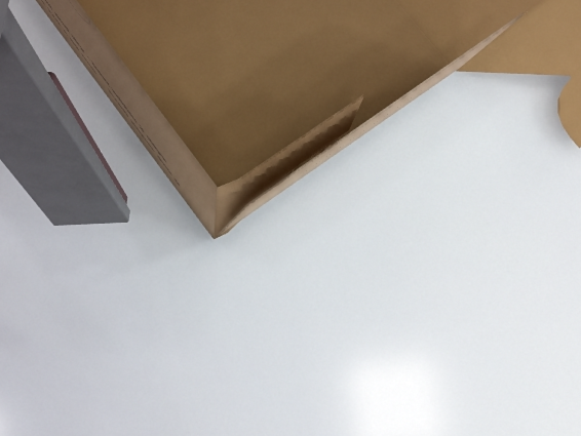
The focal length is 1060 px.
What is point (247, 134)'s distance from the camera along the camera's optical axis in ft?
1.379

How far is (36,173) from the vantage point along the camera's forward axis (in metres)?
0.246

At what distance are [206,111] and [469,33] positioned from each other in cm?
11.5

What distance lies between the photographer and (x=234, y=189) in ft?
1.129

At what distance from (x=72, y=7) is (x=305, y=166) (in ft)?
0.319

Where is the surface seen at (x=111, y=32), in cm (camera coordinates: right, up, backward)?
(-7.3, 7.5, -42.4)

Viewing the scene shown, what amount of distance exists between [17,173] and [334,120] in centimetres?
13.2

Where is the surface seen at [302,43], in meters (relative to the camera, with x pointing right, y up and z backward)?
(0.005, 0.072, -0.434)

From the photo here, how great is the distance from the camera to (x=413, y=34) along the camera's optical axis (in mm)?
442

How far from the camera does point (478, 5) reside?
1.450ft

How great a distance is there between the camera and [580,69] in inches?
17.10

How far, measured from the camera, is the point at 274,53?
0.431m

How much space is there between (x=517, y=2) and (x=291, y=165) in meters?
0.138

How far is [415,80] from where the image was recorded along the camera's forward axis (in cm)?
43.6

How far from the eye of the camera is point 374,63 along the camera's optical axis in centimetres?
43.6

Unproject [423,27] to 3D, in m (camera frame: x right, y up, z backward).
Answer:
(0.056, 0.080, -0.443)

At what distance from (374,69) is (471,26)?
45 mm

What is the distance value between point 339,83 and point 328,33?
0.023 m
